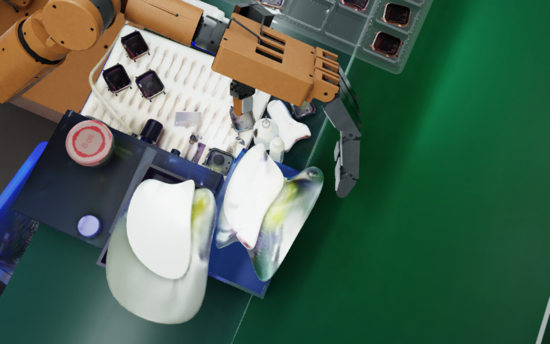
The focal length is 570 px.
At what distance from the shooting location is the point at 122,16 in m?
1.416

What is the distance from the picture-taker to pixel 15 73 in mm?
730

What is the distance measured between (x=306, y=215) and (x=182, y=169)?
194mm

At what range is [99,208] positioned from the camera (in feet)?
2.689

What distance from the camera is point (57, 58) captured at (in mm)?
728

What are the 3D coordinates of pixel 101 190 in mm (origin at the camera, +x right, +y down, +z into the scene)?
(-252, 26, 827)

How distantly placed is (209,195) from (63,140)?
9.70 inches

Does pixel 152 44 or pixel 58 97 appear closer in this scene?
pixel 152 44

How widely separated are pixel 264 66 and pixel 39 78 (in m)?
0.303

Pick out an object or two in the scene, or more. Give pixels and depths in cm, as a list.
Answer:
- watch case (118, 81): 93.3 cm
- small grey block (196, 115): 91.8 cm

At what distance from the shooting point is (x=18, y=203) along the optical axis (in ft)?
2.685

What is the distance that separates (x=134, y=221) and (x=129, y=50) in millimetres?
328

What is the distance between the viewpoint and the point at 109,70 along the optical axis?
93.3 centimetres

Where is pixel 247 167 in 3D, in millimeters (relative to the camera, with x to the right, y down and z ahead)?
(-41, -6, 847)

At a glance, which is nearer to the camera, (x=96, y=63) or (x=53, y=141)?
(x=53, y=141)

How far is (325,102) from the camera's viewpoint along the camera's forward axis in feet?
2.409

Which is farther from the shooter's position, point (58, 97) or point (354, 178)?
point (58, 97)

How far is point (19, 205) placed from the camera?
81.8 cm
